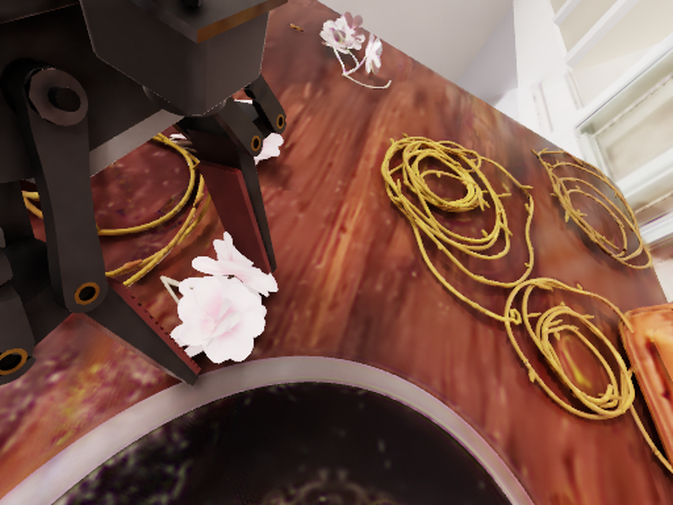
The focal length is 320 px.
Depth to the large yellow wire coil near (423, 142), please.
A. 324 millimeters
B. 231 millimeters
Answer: A. 324 millimeters
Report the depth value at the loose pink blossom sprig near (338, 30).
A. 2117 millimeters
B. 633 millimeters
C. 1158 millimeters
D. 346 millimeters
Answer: D. 346 millimeters
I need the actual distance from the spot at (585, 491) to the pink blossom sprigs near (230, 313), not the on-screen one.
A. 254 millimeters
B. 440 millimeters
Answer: A. 254 millimeters
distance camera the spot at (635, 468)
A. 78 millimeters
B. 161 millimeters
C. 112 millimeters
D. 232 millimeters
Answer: D. 232 millimeters
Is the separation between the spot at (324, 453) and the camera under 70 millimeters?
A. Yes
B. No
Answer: B. No
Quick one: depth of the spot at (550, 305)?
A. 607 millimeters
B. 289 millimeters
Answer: B. 289 millimeters
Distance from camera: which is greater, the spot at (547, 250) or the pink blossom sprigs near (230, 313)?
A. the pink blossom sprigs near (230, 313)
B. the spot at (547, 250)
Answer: B. the spot at (547, 250)
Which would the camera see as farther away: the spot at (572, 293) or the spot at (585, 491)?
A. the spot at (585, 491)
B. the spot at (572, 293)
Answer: B. the spot at (572, 293)
